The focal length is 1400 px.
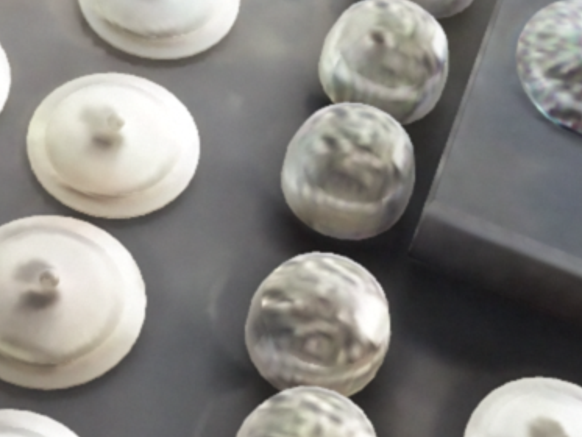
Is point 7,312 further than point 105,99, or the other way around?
point 105,99

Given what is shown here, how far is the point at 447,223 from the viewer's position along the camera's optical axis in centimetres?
21.0

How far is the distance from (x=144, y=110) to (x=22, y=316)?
0.041 m

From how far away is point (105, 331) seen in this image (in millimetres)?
204

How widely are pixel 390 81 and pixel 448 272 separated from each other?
3.2 centimetres

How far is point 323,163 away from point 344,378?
0.034 m

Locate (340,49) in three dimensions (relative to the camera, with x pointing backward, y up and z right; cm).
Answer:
(-22.8, 2.8, 0.8)

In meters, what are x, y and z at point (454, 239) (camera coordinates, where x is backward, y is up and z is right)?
(-0.213, -0.003, 0.025)

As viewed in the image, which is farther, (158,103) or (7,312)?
(158,103)

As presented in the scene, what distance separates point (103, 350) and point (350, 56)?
0.206 ft

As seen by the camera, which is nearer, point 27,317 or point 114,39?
point 27,317

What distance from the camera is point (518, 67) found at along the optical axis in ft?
0.727

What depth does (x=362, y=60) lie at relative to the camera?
8.90 inches

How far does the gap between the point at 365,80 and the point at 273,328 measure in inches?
1.92

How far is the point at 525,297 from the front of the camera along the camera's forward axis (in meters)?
0.219

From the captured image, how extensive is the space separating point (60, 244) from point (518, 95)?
7.5 centimetres

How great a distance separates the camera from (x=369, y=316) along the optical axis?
0.656ft

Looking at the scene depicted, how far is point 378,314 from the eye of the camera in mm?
202

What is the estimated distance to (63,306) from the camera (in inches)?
7.99

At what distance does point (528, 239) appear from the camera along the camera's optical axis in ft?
0.679

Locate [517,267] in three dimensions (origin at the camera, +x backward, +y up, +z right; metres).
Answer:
(-0.213, -0.007, 0.034)
